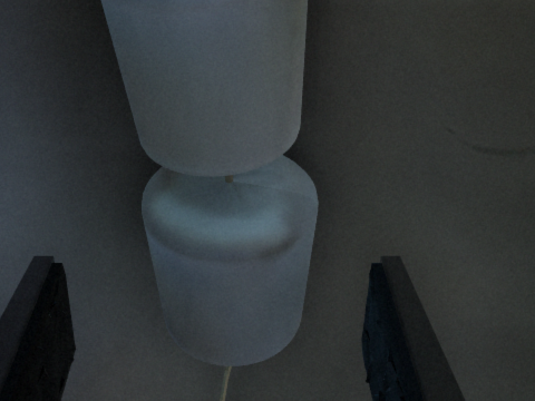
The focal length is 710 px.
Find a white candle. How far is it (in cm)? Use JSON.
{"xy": [242, 247], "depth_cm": 13.9}
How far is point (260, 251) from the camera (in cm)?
13.9
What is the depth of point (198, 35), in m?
0.12
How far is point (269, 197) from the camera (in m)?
0.15
